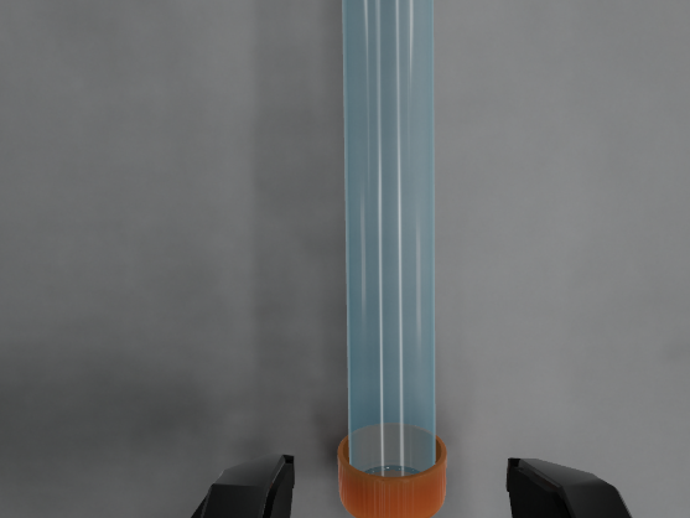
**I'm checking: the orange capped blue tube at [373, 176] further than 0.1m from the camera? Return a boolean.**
True

